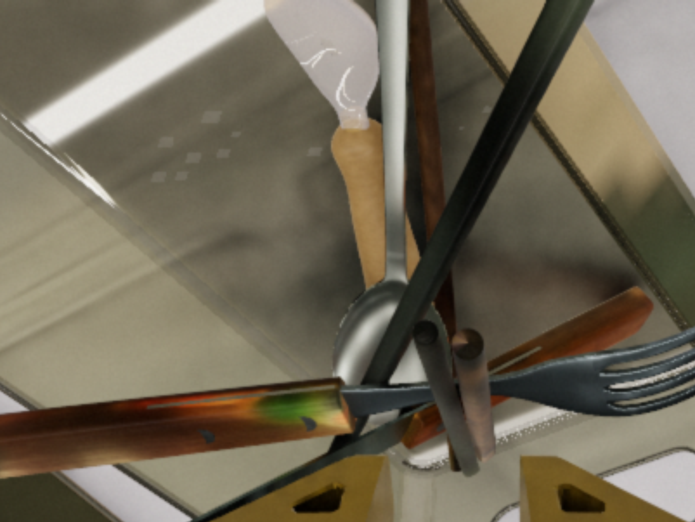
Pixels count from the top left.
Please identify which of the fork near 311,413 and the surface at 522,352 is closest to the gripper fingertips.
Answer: fork near 311,413
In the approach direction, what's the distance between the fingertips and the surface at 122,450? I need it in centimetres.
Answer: 8.0
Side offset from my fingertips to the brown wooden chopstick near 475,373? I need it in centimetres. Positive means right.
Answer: 0.2
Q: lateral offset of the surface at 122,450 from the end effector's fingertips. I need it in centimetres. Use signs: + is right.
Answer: -8.6
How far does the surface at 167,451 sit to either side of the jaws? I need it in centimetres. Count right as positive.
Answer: -7.5
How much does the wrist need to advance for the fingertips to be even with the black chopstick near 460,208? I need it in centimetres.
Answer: 8.1
